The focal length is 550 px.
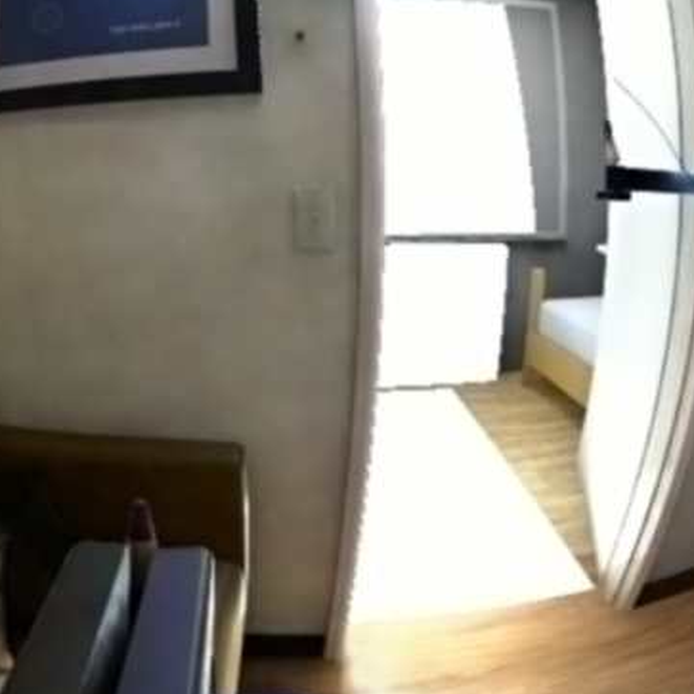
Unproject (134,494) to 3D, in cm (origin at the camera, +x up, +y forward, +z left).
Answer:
(-31.7, 105.6, 41.5)

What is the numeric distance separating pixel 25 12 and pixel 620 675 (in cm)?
216.4

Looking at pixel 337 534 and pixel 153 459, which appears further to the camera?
pixel 337 534

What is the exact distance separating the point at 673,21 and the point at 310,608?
68.42 inches

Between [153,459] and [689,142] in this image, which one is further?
[689,142]

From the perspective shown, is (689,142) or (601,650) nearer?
(689,142)

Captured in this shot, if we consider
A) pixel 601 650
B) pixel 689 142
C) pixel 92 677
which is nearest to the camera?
pixel 92 677

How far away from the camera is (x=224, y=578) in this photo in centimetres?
104.9

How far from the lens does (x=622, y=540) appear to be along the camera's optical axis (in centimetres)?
154.6

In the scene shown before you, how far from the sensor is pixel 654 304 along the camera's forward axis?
1495mm

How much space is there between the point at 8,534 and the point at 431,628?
3.853ft

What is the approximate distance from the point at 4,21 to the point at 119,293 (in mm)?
615

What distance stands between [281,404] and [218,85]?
637mm

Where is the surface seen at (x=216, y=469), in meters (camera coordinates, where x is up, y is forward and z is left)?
(-0.247, 1.061, 0.245)

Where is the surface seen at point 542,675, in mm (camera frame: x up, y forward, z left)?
(-906, 1301, -579)

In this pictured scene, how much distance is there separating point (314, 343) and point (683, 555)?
1.391 meters

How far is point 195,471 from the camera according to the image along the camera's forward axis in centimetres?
105.6

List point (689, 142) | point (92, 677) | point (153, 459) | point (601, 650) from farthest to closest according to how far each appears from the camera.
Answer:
point (601, 650) → point (689, 142) → point (153, 459) → point (92, 677)

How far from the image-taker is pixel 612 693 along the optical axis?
3.954 feet

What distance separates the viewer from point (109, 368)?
1.057 meters

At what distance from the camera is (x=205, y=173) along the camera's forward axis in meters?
0.962

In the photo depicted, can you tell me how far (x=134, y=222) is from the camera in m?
0.973

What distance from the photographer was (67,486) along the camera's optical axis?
3.414 feet
